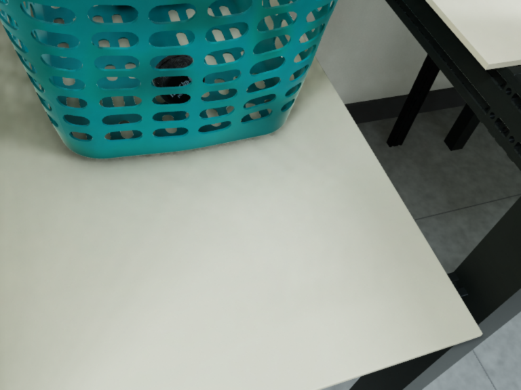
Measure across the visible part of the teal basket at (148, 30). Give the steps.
Actual size ≈ 19.0 cm
Edge pixels: (29, 79), (304, 79)
Size in pixels = 304 - 29 = 275 px
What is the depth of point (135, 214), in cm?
37.3
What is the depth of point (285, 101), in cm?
40.2
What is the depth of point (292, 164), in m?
0.422
